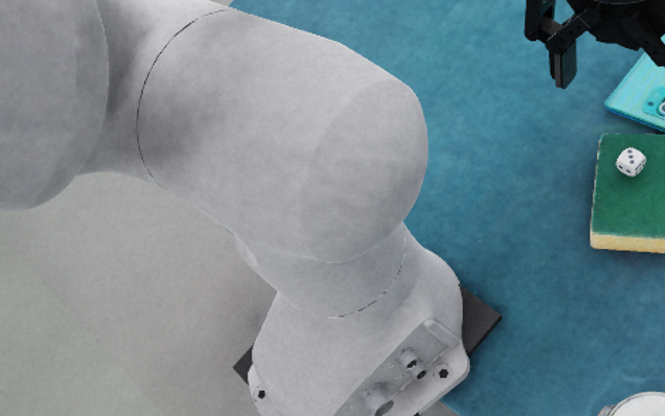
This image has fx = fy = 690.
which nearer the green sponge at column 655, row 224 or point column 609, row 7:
point column 609, row 7
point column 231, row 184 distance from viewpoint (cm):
31.4
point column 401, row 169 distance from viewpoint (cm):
31.0
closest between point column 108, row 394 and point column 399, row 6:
point column 399, row 6
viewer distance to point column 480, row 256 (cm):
65.7
